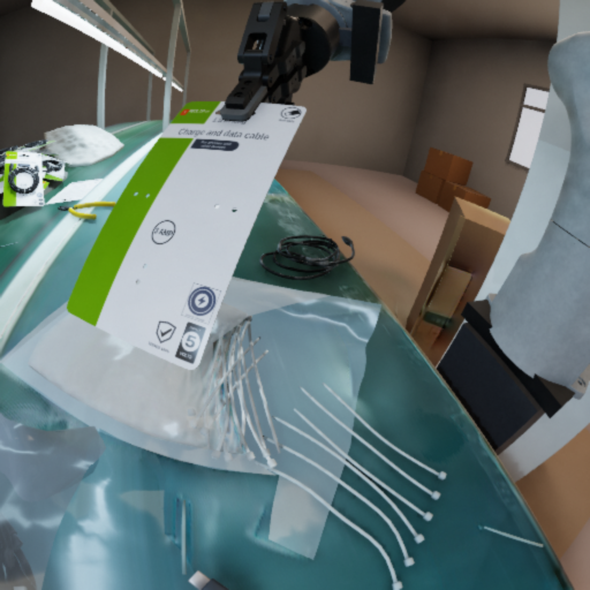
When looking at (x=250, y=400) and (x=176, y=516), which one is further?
(x=250, y=400)

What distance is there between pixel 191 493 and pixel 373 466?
11.4cm

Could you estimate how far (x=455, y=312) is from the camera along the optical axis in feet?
3.30

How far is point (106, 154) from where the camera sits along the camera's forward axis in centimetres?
85.2

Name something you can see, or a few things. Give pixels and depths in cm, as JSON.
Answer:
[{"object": "black coil", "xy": [304, 259], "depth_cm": 32.0}, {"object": "white tie", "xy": [443, 475], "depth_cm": 15.5}]

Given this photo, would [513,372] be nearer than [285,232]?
Yes

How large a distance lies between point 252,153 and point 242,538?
22.0 centimetres

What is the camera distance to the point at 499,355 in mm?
272

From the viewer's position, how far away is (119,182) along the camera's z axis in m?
0.59

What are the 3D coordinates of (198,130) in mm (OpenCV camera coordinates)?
(-67, -114, 177)

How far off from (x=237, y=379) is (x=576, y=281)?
1.010 ft

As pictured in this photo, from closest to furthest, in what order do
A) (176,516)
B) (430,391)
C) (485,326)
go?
(176,516)
(430,391)
(485,326)

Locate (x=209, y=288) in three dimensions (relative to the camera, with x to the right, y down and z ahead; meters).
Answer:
(-0.041, -0.003, 0.138)

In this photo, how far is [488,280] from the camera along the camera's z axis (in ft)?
2.39

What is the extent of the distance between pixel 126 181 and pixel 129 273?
611 mm

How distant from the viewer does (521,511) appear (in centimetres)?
12.9

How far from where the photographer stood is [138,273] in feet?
0.47

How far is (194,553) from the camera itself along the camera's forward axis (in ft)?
0.35
